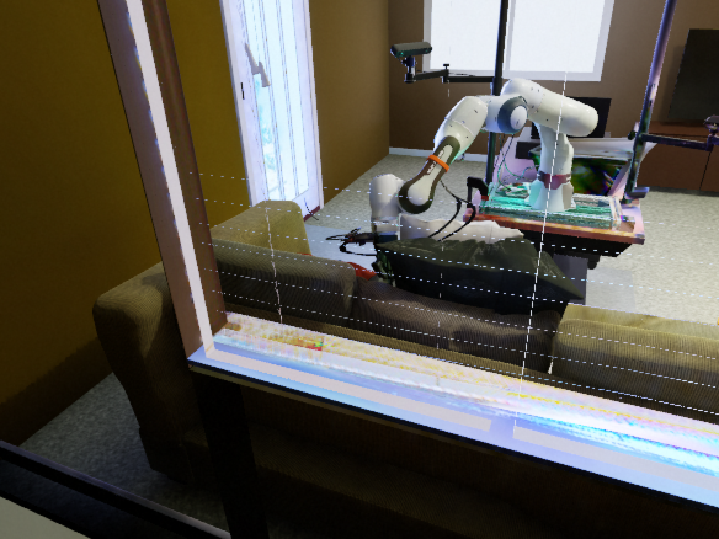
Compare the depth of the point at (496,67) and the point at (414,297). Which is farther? the point at (496,67)
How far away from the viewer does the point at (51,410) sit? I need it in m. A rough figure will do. approximately 2.0 meters
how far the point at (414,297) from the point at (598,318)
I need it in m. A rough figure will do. approximately 0.9 meters
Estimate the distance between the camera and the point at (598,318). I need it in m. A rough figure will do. approximately 1.8 meters
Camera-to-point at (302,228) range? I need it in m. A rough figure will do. approximately 2.1 meters
